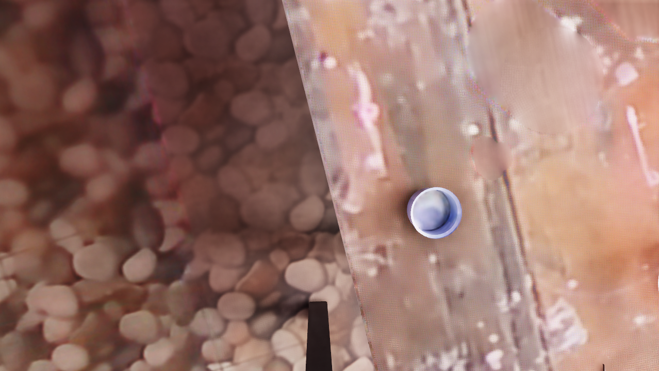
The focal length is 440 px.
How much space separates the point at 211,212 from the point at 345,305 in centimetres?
37.7

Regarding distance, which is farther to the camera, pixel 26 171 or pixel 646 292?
pixel 26 171

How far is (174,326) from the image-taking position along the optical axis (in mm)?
1024

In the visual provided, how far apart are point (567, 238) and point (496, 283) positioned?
2.30 inches

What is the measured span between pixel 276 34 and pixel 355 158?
77.0 centimetres

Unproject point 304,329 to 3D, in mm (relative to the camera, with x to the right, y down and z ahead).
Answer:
(-58, 337, 1034)

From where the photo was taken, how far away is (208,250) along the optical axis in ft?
3.330

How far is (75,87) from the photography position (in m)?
0.982

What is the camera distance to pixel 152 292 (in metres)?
1.018

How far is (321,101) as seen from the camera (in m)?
0.296

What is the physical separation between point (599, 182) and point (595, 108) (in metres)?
0.051

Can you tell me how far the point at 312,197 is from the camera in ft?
3.326

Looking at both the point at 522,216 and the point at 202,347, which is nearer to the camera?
the point at 522,216

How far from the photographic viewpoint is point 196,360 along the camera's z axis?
1.031 metres

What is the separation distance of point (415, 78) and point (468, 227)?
0.354 feet

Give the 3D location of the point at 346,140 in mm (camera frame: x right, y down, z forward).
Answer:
(12, -30, 299)

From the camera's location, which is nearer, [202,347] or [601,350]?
[601,350]

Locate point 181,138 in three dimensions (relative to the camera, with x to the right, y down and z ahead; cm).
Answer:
(-33.3, -10.6, 99.6)

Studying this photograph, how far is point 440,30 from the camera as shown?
0.970 feet

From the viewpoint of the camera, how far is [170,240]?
101.1cm

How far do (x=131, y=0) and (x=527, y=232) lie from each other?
0.982m
